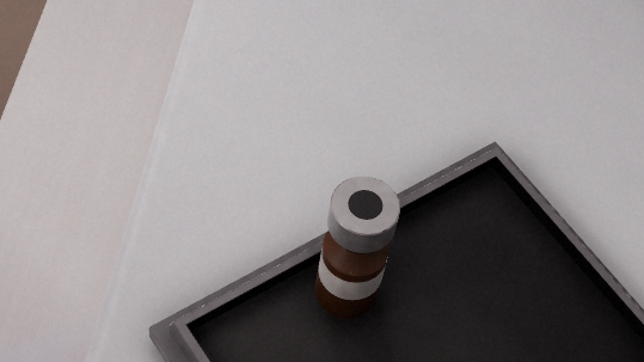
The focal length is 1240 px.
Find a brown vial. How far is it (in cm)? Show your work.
Pixel: (342, 268)
Edges: (323, 241), (388, 254)
Size in pixels = sqrt((388 - 323)^2 + (254 - 241)^2) = 66 px
True size: about 1.6 cm
Depth = focal length * true size / size in pixels = 1240 * 1.6 / 66 = 30.1 cm
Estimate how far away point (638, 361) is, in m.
0.310
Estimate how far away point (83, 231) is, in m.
0.400
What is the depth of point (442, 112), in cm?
36.0
